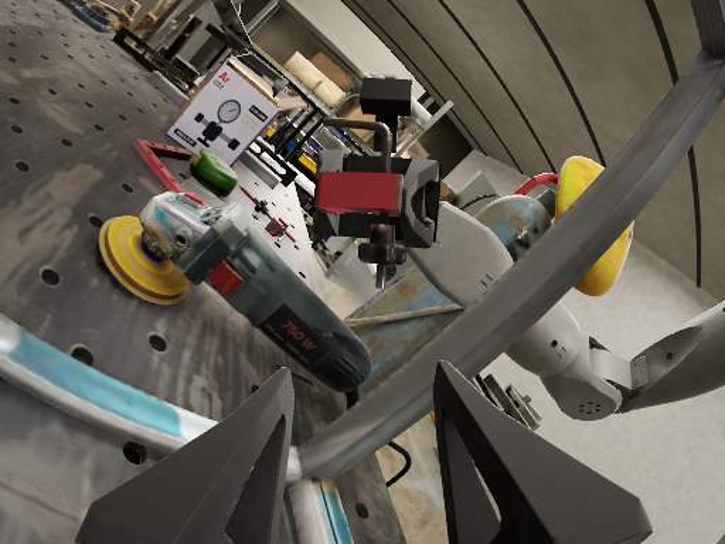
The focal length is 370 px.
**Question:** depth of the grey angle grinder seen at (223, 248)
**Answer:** approx. 267 mm

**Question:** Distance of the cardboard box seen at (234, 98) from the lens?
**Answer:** approx. 570 mm

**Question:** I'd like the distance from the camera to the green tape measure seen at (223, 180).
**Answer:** approx. 543 mm

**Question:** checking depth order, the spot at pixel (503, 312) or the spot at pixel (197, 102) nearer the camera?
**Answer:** the spot at pixel (503, 312)

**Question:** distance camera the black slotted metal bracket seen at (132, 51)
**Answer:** approx. 756 mm

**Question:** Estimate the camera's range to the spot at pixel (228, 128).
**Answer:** approx. 597 mm

